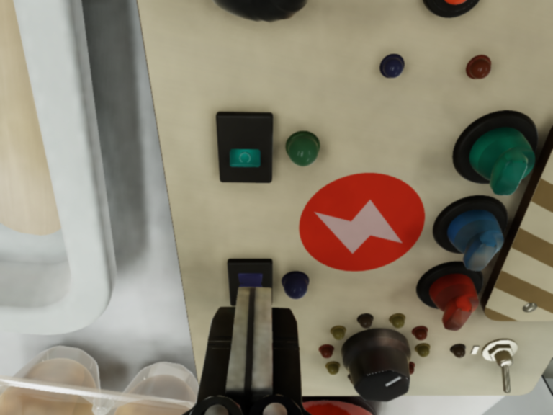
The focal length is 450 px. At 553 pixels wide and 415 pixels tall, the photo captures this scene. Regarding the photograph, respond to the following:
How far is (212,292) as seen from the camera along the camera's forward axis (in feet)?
0.53

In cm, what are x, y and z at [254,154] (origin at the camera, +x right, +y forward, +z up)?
(-0.6, 12.5, 1.5)

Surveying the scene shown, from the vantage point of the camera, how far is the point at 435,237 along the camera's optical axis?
0.482 ft

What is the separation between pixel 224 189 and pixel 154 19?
51mm

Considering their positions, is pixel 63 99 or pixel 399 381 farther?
pixel 399 381

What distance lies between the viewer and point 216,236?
147mm

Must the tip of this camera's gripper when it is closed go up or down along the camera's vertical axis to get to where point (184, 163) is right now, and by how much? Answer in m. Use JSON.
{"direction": "up", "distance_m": 0.045}

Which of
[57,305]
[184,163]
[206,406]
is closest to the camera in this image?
[206,406]

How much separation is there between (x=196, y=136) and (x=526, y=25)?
88mm

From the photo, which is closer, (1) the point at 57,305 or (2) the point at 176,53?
(2) the point at 176,53

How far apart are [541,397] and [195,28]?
5.222 ft

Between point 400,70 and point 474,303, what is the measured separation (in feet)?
0.28

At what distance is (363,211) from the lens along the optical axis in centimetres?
14.1

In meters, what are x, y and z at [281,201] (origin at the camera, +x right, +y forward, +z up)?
(0.001, 0.139, 0.002)

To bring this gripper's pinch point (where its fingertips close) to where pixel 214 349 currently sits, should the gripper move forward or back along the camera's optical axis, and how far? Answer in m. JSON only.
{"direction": "back", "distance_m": 0.022}

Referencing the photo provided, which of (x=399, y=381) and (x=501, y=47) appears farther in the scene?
(x=399, y=381)

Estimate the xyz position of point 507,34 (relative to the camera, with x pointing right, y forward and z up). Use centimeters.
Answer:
(5.6, 11.0, 4.2)

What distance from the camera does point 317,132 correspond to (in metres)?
0.12

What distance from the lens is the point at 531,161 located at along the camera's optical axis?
12.0cm

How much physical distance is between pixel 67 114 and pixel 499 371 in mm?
192

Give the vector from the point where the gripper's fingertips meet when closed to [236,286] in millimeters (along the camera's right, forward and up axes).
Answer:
(-7, 16, 5)

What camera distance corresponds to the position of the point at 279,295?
164 mm

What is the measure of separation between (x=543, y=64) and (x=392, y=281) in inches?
3.22

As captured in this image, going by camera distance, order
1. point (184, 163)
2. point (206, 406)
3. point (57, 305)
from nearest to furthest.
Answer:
1. point (206, 406)
2. point (184, 163)
3. point (57, 305)

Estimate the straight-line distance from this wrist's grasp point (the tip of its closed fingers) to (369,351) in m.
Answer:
0.06

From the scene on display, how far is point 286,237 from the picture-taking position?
148 mm

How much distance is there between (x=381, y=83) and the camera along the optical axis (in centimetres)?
11.7
